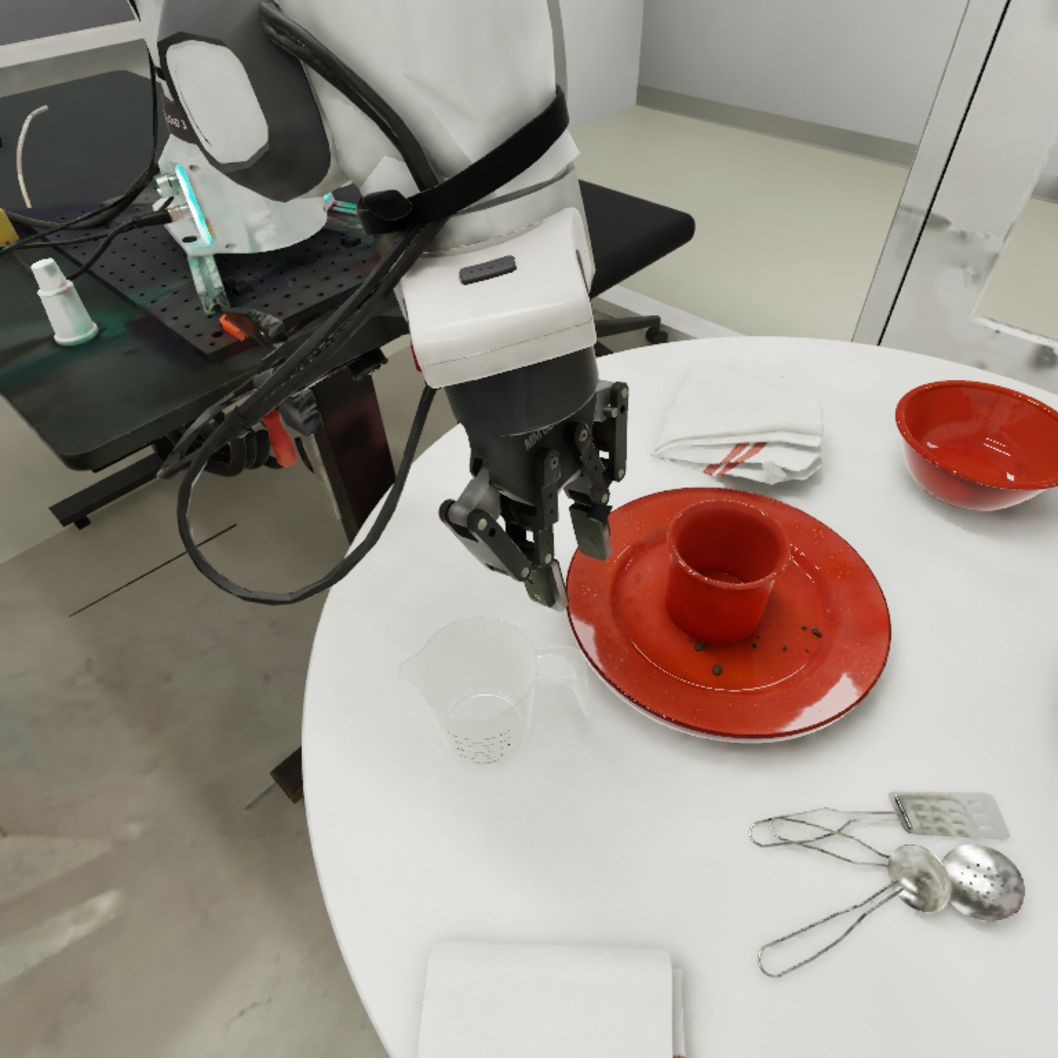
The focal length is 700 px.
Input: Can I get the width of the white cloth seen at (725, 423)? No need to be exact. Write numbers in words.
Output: seventeen centimetres
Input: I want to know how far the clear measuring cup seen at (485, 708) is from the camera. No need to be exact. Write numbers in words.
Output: fifty-five centimetres
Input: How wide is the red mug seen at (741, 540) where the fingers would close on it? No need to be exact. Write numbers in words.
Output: eight centimetres
